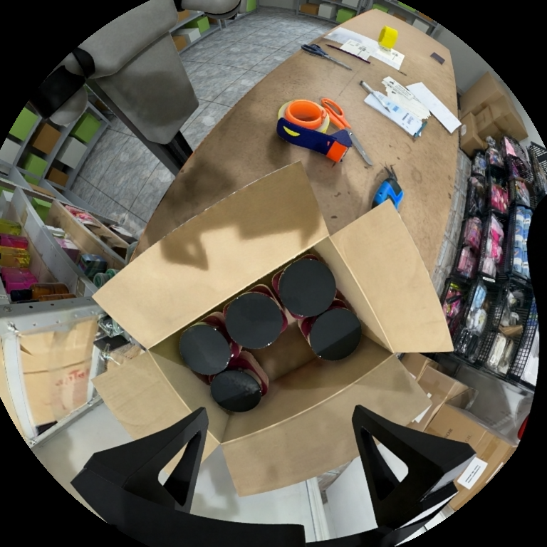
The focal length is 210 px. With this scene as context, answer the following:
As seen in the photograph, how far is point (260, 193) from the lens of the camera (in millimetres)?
182

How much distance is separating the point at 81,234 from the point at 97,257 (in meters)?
0.212

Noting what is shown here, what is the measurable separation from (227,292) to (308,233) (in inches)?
4.39

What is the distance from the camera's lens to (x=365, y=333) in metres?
0.323

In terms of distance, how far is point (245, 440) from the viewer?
0.223 metres

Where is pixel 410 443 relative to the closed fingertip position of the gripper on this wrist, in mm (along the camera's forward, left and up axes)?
(-54, -48, 20)

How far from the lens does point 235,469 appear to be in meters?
0.193

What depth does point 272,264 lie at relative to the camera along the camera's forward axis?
23.1cm

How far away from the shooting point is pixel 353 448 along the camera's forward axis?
172 mm

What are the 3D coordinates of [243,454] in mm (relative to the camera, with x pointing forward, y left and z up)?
(208, 41, -252)

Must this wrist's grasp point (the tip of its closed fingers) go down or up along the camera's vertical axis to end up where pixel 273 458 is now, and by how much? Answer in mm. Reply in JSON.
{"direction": "down", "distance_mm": 156}

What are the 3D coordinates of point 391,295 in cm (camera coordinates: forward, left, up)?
(19.8, -12.7, -2.4)

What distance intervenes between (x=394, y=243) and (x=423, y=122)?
0.570m

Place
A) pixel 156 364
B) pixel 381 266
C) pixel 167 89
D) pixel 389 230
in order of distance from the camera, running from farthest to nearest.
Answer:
pixel 167 89 > pixel 156 364 > pixel 381 266 > pixel 389 230

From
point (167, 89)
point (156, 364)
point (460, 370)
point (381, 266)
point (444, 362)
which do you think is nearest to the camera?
point (381, 266)

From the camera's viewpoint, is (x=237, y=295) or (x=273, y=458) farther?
(x=237, y=295)

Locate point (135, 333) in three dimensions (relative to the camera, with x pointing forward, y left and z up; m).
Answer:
(0.217, 0.177, -0.077)

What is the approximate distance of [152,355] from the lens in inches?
9.16

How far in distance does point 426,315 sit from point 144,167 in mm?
1925

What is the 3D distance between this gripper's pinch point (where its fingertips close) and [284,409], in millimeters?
187

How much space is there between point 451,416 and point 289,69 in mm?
1655

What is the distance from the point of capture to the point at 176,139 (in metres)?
0.575

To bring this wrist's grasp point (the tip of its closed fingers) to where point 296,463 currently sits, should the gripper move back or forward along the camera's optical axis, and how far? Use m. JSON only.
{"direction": "forward", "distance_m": 0.080}

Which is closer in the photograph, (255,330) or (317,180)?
(255,330)

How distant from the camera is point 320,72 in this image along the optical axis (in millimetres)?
375

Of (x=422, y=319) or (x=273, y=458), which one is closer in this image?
(x=422, y=319)
